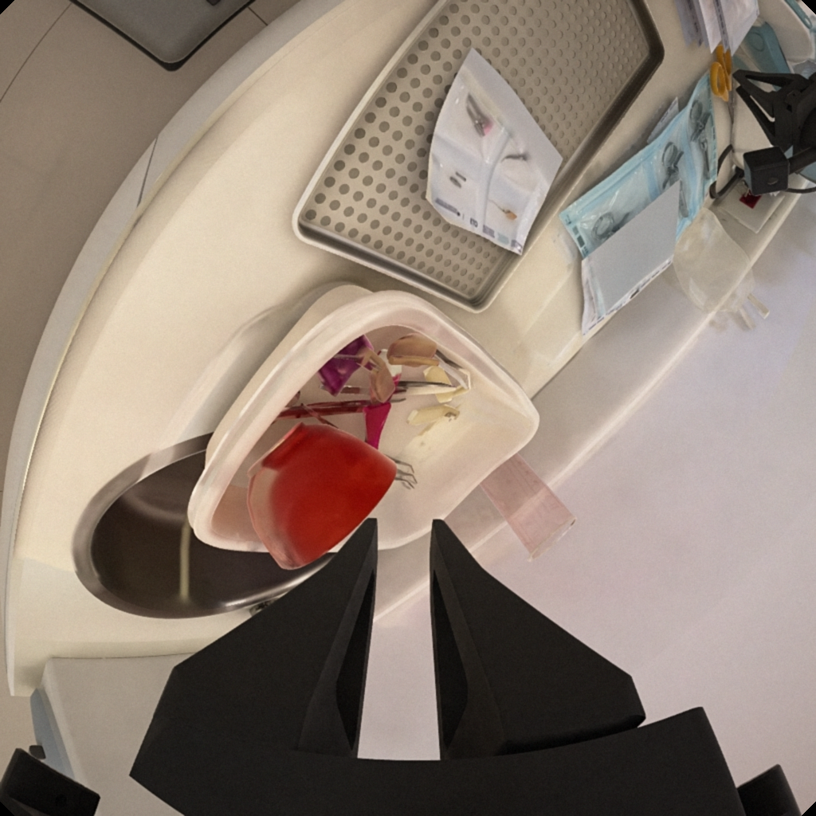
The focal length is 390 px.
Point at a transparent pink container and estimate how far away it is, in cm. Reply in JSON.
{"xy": [510, 478], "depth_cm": 41.2}
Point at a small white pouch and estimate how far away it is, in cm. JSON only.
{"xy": [468, 180], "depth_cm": 20.3}
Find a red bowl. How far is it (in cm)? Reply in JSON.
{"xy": [331, 474], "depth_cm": 23.2}
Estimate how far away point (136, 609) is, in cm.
35.5
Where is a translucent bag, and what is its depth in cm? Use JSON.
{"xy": [708, 261], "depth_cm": 39.2}
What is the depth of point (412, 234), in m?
0.228
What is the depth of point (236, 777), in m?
0.025
